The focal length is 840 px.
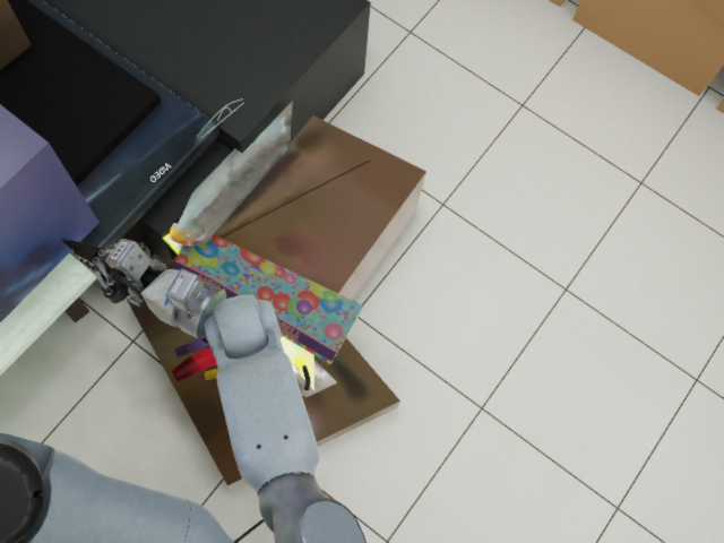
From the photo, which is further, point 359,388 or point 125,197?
point 359,388

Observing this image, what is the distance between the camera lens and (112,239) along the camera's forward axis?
1403mm

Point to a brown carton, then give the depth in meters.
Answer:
(308, 209), 1.506 meters

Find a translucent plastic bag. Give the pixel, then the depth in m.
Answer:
(196, 218), 1.472 m

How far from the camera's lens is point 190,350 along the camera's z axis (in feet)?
4.80

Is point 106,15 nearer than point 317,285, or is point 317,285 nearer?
point 317,285

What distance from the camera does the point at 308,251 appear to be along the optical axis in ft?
4.85

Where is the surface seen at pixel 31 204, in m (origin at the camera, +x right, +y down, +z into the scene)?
(-0.463, -0.094, 1.179)

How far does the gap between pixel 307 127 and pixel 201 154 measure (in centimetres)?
20.0

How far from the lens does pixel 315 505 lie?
91.3 centimetres

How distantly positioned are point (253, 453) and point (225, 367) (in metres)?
0.14

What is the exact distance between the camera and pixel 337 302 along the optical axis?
4.720 ft

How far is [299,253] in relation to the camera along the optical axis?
4.841 ft

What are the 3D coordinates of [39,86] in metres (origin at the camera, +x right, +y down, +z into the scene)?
(-0.561, -0.321, 1.463)

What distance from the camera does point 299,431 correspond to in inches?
39.30

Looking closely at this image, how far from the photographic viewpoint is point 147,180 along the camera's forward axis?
1.44 meters

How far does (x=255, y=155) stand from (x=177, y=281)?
0.49 metres

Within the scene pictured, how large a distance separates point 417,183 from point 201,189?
0.39m

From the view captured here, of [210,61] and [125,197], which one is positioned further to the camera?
[210,61]

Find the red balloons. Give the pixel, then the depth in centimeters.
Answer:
[184,372], 145.3 centimeters
